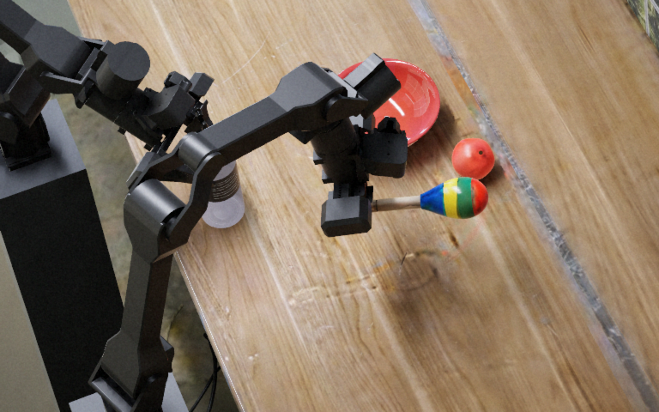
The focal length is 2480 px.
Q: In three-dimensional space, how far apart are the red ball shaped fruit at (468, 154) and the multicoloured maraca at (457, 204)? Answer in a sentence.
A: The estimated distance from the multicoloured maraca at (457, 204) to the red ball shaped fruit at (468, 154) is 0.18 m.
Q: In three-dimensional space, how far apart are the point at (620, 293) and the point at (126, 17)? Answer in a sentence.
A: The estimated distance from the point at (126, 17) to the point at (620, 293) is 0.87 m.
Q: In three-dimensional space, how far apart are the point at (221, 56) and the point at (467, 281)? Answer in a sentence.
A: The estimated distance from the point at (467, 281) to the point at (221, 56) is 0.54 m.
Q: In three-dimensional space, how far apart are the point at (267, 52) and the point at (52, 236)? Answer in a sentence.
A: The estimated distance from the point at (52, 236) to the point at (267, 52) is 0.41 m.
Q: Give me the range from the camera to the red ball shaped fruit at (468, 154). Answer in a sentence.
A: The range from the camera to the red ball shaped fruit at (468, 154) is 3.36 m.
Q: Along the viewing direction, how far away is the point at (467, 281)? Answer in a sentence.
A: The camera sees the point at (467, 281) at a depth of 3.30 m.
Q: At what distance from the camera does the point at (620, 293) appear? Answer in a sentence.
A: The z-distance from the camera to the point at (620, 293) is 3.26 m.
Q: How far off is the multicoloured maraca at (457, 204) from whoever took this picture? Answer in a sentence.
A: The multicoloured maraca at (457, 204) is at a depth of 3.19 m.
